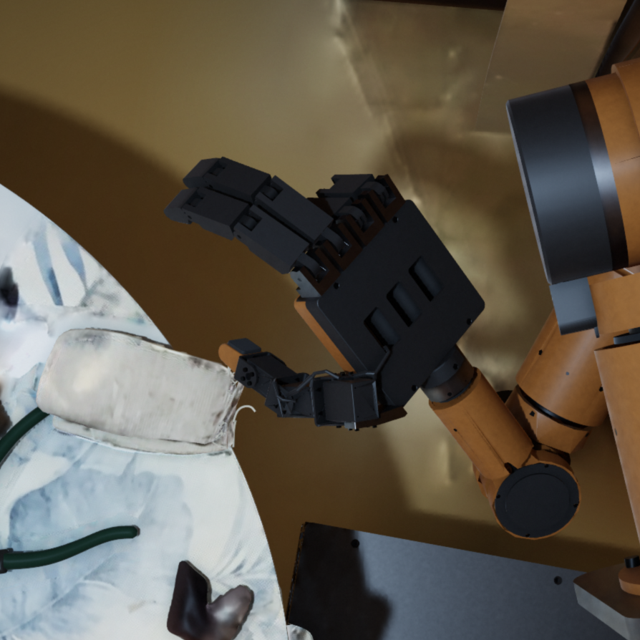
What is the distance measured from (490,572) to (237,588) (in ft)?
1.586

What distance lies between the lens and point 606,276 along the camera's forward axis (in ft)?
4.051

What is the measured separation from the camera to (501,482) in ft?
4.152

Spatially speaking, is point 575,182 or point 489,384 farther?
point 489,384

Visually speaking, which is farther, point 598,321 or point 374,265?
point 374,265

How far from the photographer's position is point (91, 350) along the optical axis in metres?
1.339

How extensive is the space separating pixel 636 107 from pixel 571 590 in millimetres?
951

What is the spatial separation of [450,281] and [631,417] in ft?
1.058

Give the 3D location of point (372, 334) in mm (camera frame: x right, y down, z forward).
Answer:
(41, 12, 1178)

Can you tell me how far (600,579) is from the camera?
3.272 ft

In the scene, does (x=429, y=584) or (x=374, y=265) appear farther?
(x=429, y=584)

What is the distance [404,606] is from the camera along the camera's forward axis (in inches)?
67.57

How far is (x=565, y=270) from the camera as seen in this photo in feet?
3.050

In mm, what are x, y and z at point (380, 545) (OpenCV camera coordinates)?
(70, 260, 1726)

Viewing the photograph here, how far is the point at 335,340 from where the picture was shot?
1.163 metres

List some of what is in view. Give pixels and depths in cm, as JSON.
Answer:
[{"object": "off-white cloth", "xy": [89, 389], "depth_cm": 133.3}, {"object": "green pliers", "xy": [24, 560], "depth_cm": 131.3}]

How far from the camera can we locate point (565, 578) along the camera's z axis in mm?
1731

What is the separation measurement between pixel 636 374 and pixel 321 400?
0.337 meters
